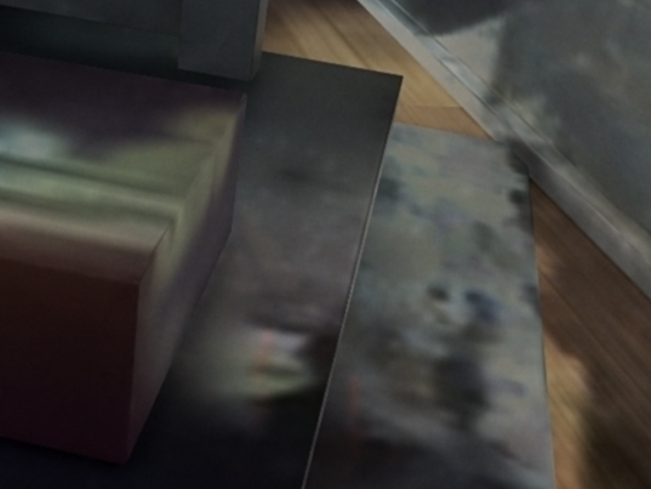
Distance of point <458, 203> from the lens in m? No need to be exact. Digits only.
0.72
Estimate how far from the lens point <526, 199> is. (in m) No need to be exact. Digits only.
0.74
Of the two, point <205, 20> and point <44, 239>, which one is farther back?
point <205, 20>
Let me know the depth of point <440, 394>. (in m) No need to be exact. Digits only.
0.52
